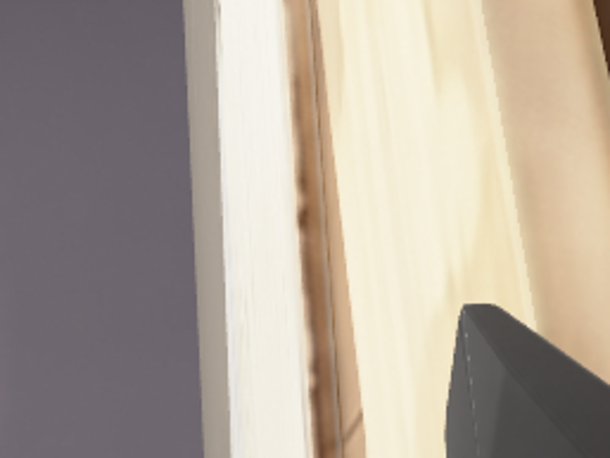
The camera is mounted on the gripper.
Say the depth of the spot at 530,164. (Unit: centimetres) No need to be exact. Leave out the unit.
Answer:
23
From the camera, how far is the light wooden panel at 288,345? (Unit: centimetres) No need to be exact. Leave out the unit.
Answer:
56
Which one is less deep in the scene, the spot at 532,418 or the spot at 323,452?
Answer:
spot at 532,418
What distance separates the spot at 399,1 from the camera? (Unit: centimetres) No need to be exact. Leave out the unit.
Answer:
30
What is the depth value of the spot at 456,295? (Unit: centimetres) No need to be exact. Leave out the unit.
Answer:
26
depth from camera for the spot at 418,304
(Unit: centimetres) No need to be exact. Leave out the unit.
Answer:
29
